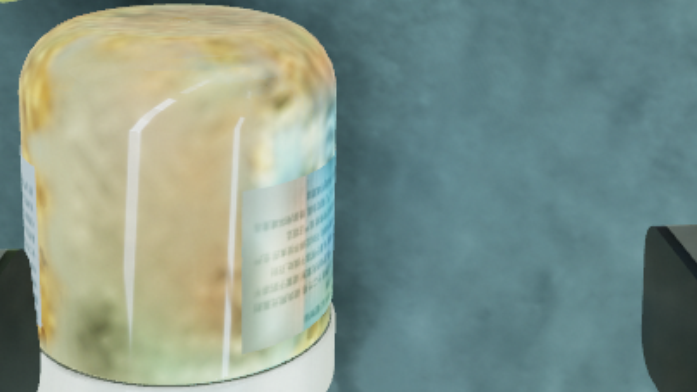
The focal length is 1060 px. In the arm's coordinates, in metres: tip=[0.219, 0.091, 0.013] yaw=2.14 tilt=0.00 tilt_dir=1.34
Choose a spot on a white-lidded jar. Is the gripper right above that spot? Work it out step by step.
White-lidded jar: pixel (219, 213)
Spot straight below the gripper: (334, 94)
Gap right in the picture ≈ -0.021 m
Gap up in the picture ≈ -0.005 m
Picture right, in the arm's axes = (cos(yaw), sin(yaw)) = (cos(2.14), sin(2.14)) = (-0.539, 0.842)
Picture up, in the arm's axes = (-sin(yaw), cos(yaw)) = (-0.842, -0.539)
Move = gap right × picture right + gap up × picture up = -0.021 × (-0.539, 0.842) + (-0.005) × (-0.842, -0.539) = (0.016, -0.015) m
Target = tip + move = (0.219, 0.091) + (0.016, -0.015) = (0.235, 0.076) m
Length of the move = √(0.016² + (-0.015)²) = 0.022 m
Lined up (within 0.02 m)? 0.022 ≥ 0.02, so no
